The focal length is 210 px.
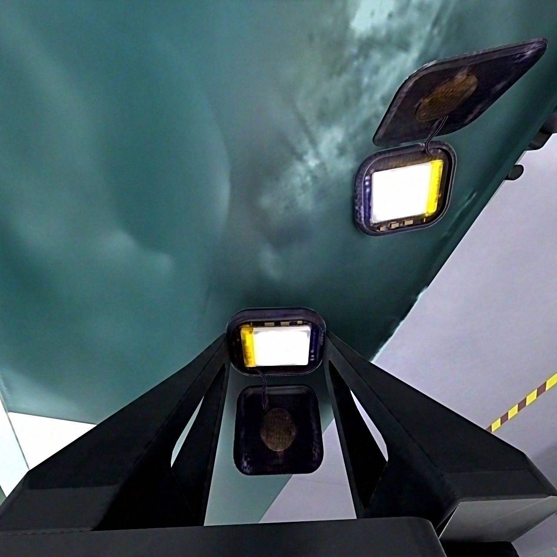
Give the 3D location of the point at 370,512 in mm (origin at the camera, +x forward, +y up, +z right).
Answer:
(64, -71, 28)

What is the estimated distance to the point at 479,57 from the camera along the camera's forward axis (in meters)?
0.062

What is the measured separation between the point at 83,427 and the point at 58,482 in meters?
0.254

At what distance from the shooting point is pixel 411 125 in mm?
89

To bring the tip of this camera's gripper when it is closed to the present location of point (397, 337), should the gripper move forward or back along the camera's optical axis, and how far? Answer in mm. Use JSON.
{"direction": "forward", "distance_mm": 1046}

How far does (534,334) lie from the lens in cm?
116.7

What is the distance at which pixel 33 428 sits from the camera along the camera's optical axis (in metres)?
0.206

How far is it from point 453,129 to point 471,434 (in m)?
0.116

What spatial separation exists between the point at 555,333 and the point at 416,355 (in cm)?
74.0

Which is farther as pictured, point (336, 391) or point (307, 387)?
point (307, 387)

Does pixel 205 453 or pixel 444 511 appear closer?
pixel 444 511

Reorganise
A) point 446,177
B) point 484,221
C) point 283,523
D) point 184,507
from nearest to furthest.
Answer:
point 283,523, point 184,507, point 446,177, point 484,221

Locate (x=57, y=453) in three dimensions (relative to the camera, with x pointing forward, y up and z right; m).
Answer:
(0.042, -0.034, -0.043)

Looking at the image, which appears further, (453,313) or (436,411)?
(453,313)

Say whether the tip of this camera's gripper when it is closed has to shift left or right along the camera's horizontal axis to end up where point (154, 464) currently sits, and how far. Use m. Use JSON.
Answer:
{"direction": "left", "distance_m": 0.026}

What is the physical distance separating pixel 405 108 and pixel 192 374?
0.397ft

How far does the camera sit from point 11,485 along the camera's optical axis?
253 millimetres

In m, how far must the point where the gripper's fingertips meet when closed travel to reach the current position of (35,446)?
0.307

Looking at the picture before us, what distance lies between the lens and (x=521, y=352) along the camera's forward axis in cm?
122.5

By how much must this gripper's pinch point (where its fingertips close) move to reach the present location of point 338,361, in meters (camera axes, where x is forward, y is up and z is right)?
(-0.027, -0.001, 0.025)

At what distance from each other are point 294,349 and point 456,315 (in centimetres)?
135.8

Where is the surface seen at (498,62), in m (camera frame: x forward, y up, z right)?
(0.066, 0.067, 0.069)

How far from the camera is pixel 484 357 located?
123.6cm

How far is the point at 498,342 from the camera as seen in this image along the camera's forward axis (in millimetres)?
1188

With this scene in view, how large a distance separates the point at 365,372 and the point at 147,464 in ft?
0.200

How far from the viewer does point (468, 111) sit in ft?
0.281

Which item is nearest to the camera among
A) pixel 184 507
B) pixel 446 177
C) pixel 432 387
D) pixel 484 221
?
pixel 184 507
